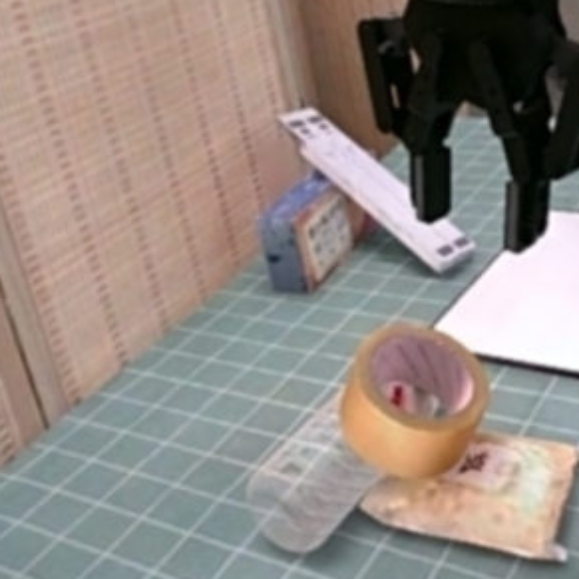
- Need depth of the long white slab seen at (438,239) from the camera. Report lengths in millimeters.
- 986 mm
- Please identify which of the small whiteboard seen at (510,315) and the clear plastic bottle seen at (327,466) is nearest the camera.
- The clear plastic bottle
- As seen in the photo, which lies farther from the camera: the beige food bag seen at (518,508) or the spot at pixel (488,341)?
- The spot at pixel (488,341)
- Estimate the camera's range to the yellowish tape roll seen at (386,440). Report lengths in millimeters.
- 642 mm
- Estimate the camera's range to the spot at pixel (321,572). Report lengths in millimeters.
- 658 mm
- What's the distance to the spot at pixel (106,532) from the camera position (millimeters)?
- 746 mm
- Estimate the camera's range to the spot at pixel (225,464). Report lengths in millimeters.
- 785 mm
